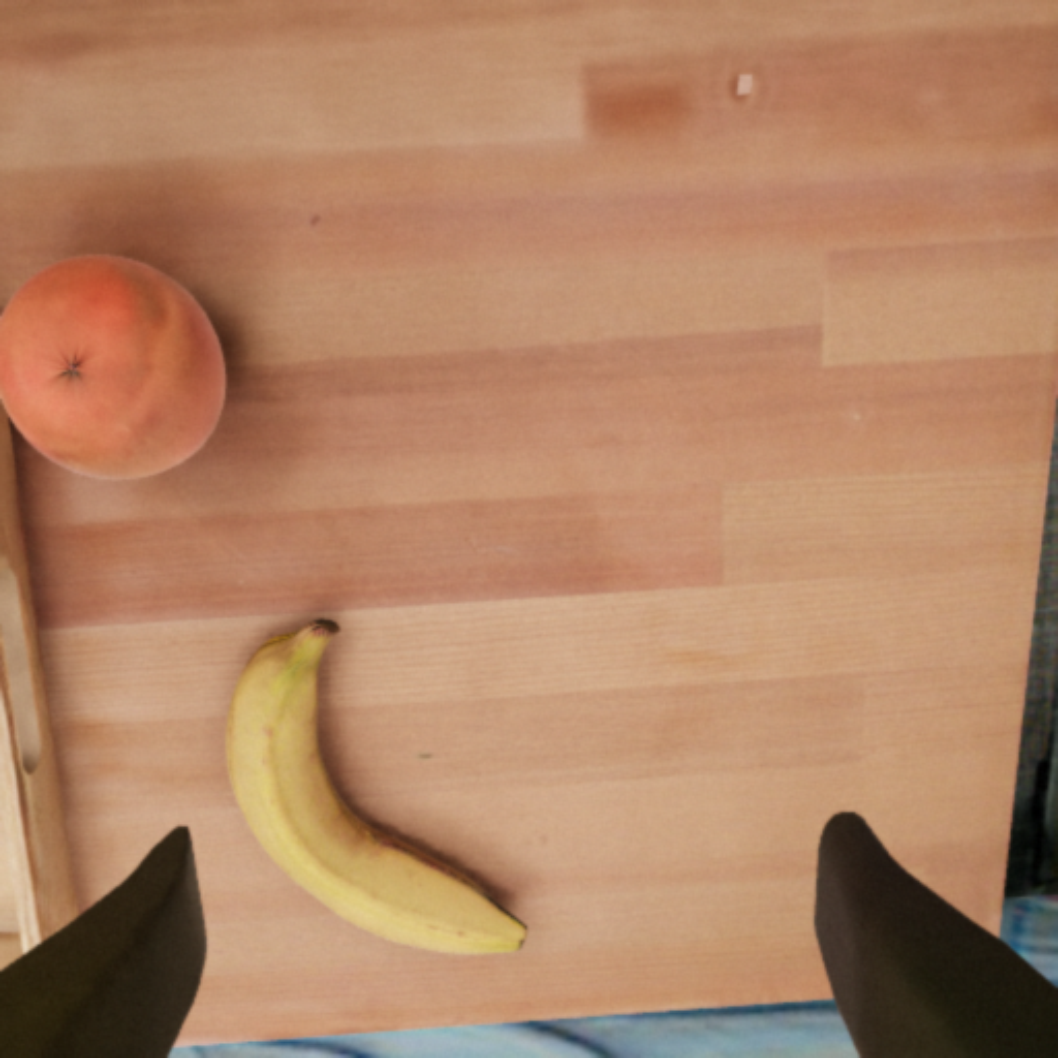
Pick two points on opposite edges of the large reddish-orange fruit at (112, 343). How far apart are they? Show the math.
Actual span ≈ 7.2 cm
Opposite edges: (112, 256), (112, 478)
Apparent span = 478 - 256 = 222 px
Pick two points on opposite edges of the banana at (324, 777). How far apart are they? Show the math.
Actual span ≈ 14.7 cm
Opposite edges: (250, 657), (433, 950)
Apparent span = sqrt((433 - 250)^2 + (950 - 657)^2) = 345 px
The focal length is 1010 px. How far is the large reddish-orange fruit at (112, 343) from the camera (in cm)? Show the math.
Distance from the camera = focal length * actual span / apparent span = 1010 * 7.2 / 222 = 32.8 cm
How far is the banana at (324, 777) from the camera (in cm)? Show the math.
Distance from the camera = focal length * actual span / apparent span = 1010 * 14.7 / 345 = 43.0 cm
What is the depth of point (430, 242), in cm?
37.3
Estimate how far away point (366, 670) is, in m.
0.423
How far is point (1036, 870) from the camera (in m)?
1.049
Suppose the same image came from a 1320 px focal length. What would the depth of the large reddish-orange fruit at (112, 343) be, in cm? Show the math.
Distance from the camera = focal length * actual span / apparent span = 1320 * 7.2 / 222 = 42.8 cm
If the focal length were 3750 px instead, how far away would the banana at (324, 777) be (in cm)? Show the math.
Distance from the camera = focal length * actual span / apparent span = 3750 * 14.7 / 345 = 159.8 cm
